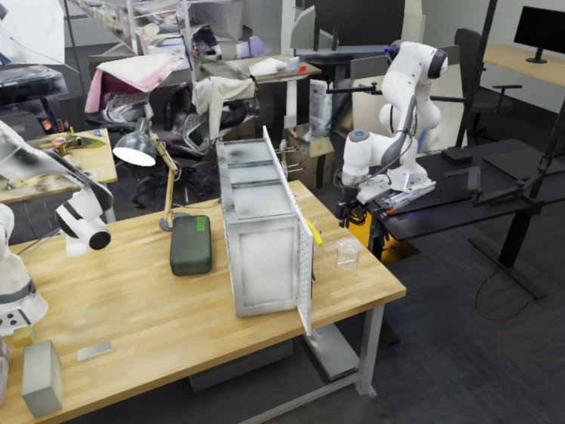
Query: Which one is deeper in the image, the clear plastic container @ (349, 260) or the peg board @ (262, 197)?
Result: The clear plastic container.
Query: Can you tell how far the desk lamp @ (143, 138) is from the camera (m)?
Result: About 1.55 metres.
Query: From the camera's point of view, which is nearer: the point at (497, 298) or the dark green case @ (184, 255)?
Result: The dark green case @ (184, 255).
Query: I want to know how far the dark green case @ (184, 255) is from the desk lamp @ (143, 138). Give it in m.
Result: About 0.46 metres.
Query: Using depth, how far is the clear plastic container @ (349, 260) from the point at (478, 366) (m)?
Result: About 1.09 metres.
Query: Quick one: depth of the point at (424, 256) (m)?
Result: About 2.87 metres.
